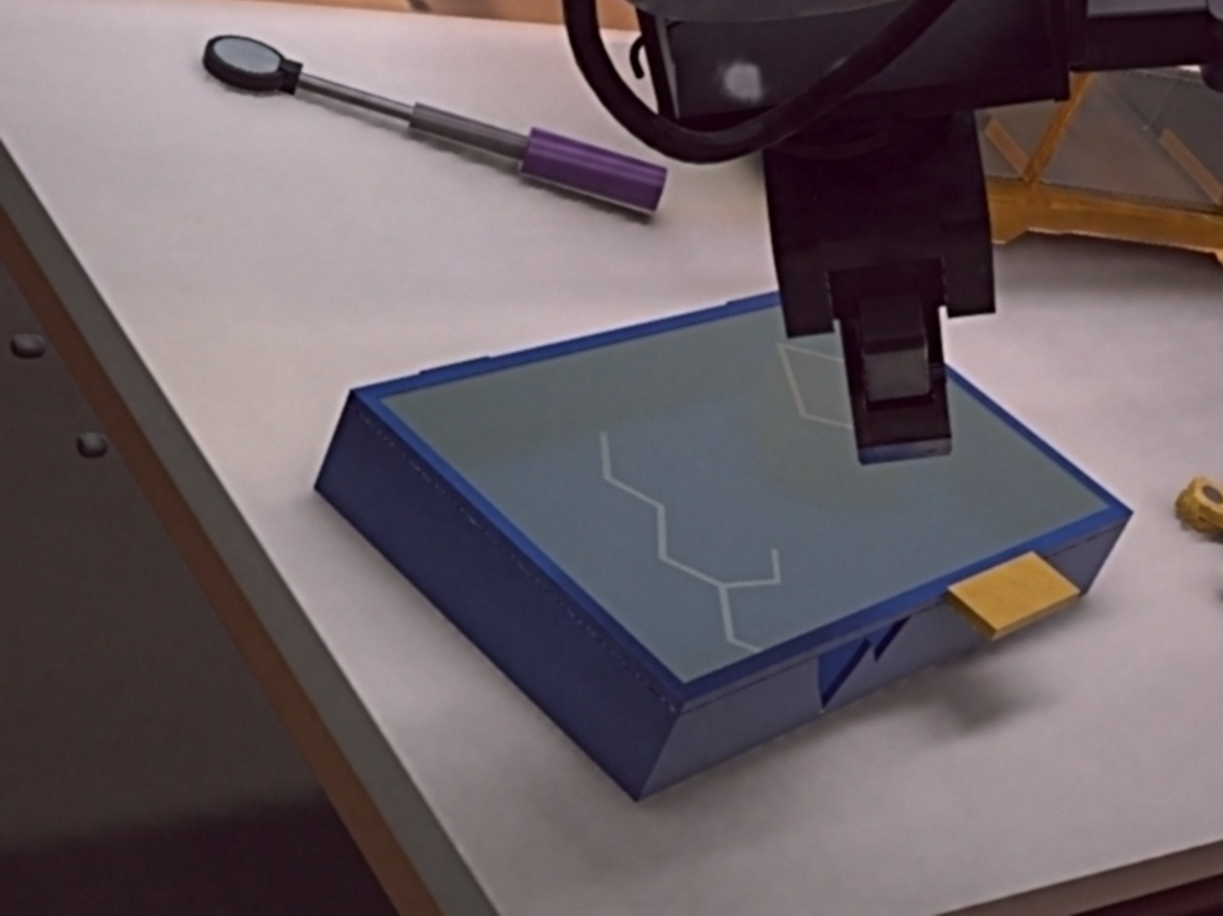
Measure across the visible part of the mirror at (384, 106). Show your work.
Physical span ≈ 18.4 cm
Opposite edges: (203, 50), (662, 193)
Span in pixels = √((662 − 203)² + (193 − 50)²) = 481 px
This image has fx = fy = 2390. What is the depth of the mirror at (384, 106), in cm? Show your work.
Depth = focal length × physical span / span in pixels = 2390 × 18.4 / 481 = 91.4 cm
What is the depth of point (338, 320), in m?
0.80
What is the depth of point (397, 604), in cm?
68.6
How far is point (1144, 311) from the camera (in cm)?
107.1
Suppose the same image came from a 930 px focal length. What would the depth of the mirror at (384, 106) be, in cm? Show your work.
Depth = focal length × physical span / span in pixels = 930 × 18.4 / 481 = 35.6 cm
